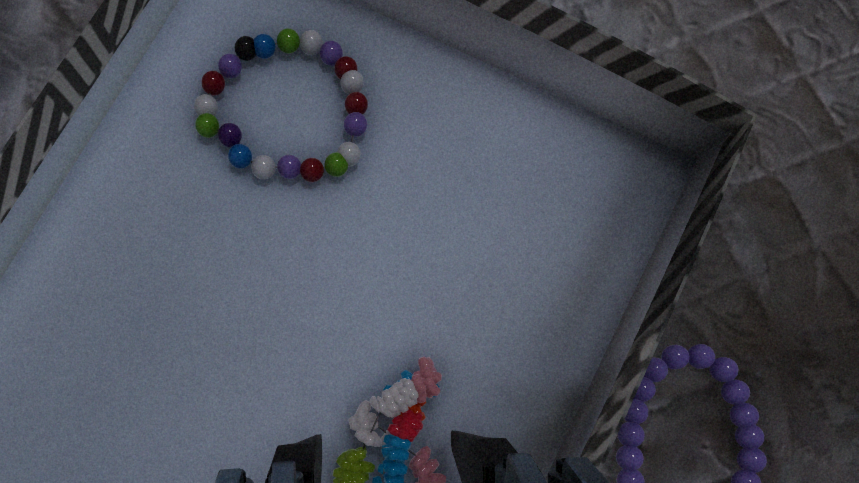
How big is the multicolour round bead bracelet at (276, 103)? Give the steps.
Real size ≈ 6.9 cm
Endpoints: (197, 98), (366, 109)
Size in pixels = √((366 - 197)² + (109 - 98)²) = 169 px
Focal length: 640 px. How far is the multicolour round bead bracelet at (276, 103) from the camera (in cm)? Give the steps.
Depth = focal length × real size / size in pixels = 640 × 6.9 / 169 = 26.1 cm
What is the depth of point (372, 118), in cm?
26.8
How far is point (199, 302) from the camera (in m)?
0.254
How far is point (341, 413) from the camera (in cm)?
24.7
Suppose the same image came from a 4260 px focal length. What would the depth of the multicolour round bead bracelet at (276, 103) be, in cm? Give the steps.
Depth = focal length × real size / size in pixels = 4260 × 6.9 / 169 = 173.9 cm
